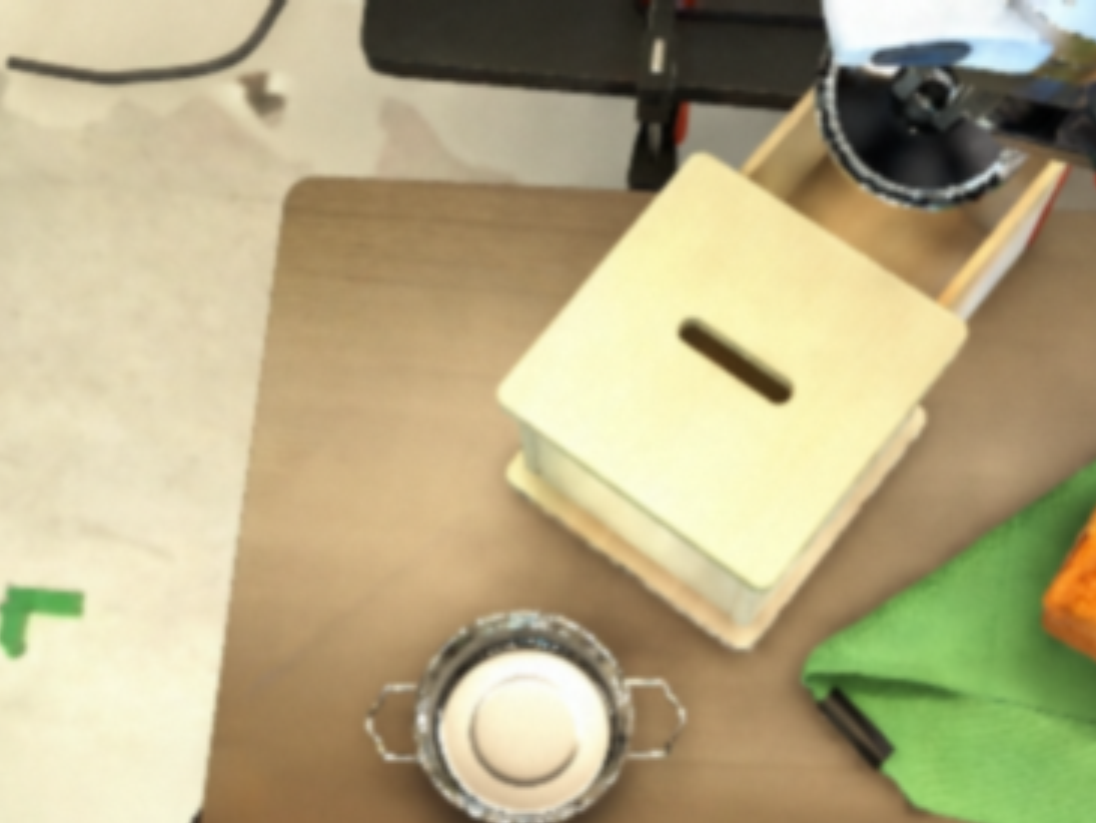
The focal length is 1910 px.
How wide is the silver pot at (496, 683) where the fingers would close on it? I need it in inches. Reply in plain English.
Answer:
4 inches wide.
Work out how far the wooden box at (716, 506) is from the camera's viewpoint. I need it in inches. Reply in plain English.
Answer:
About 32 inches.
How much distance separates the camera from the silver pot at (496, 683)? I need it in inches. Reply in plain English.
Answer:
It's 36 inches away.
